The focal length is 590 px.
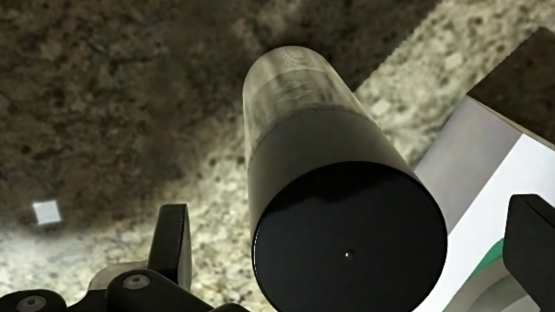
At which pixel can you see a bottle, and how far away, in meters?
(277, 84), 0.235 meters

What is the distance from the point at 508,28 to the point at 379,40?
2.65 inches

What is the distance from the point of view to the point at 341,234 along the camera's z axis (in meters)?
0.151

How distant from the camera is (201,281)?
1.154 ft

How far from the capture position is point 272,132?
188mm

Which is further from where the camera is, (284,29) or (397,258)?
(284,29)

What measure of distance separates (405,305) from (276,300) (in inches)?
1.37

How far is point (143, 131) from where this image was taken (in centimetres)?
31.7

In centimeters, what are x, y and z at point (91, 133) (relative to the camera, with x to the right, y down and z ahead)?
(-10.2, -1.2, 31.6)

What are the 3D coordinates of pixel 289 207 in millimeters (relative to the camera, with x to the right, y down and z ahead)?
(3, 13, 148)

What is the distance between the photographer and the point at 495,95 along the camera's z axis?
32.4 cm

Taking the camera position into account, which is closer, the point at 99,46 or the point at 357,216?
the point at 357,216

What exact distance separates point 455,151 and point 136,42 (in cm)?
17.3

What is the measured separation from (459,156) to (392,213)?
0.160 meters

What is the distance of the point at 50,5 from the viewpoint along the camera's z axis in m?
0.291

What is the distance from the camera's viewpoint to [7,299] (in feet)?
0.341

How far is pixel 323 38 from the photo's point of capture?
307 mm
